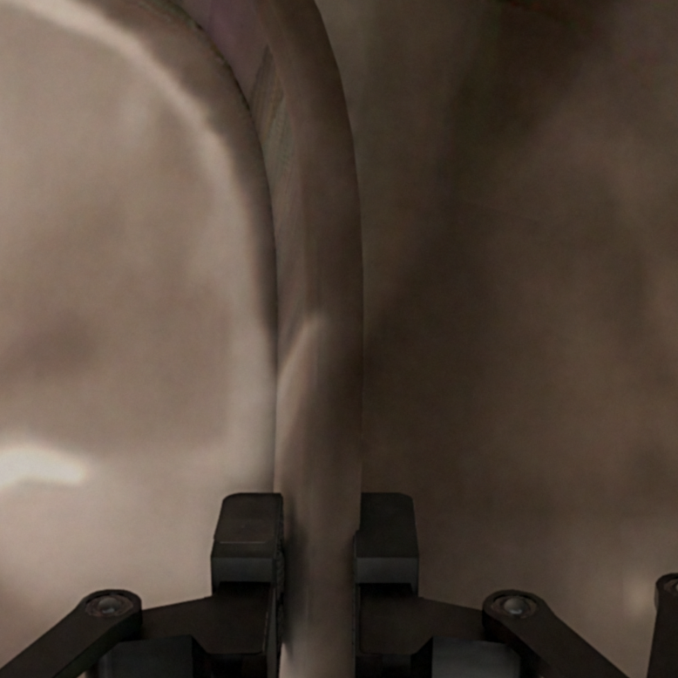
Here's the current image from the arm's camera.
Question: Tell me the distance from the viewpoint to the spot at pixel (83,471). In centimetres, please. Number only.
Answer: 18.6

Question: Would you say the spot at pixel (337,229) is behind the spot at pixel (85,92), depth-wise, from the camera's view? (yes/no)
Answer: no

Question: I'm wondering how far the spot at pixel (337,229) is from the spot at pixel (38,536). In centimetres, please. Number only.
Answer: 6.3

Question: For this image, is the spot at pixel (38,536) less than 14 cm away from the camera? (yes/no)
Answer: no

